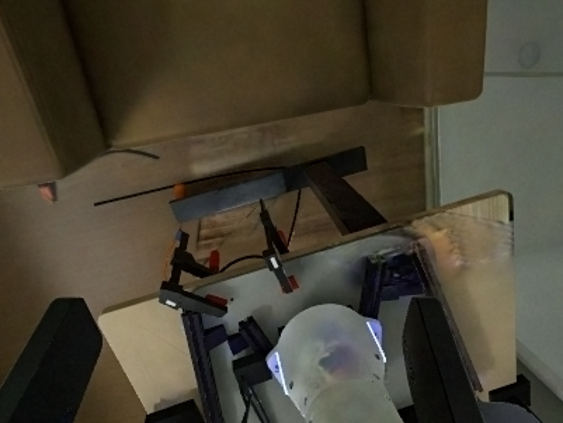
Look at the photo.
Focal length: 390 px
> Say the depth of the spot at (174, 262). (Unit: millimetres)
About 662 mm.
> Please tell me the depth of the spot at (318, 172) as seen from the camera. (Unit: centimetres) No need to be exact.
About 115 cm.
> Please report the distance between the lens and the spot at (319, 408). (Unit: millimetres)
About 443 mm.
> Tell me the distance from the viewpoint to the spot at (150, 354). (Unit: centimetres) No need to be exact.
About 63 cm.
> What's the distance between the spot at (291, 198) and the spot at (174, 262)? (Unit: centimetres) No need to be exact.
About 76 cm.
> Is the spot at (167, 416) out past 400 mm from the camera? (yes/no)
Yes.
